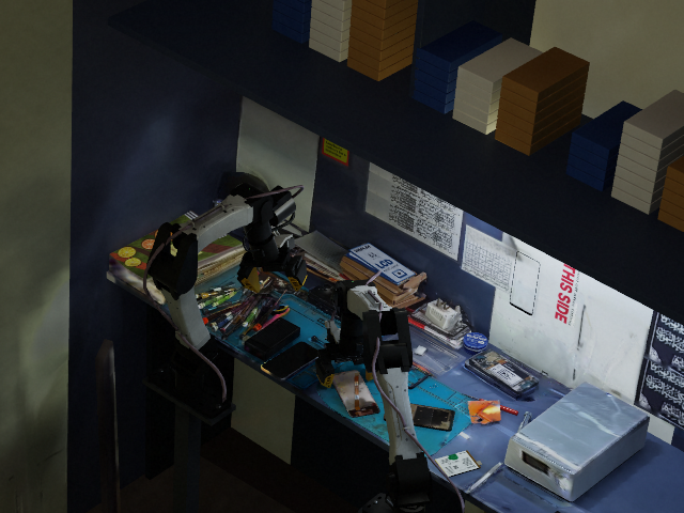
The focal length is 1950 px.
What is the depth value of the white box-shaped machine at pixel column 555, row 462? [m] Roughly 4.12m
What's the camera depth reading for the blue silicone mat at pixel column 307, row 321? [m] Roughly 4.61m
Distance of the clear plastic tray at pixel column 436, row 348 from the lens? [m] Roughly 4.55m
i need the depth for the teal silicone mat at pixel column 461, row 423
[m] Roughly 4.34m
